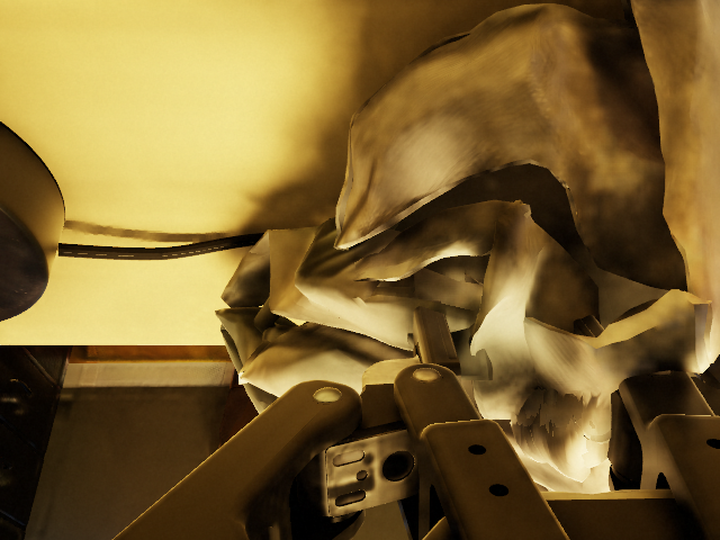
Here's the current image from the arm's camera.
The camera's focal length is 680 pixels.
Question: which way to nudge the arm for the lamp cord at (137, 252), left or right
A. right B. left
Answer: B

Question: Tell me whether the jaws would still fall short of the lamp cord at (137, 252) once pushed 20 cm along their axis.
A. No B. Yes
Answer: A

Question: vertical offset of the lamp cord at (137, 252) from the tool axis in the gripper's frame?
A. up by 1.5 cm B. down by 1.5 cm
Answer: B

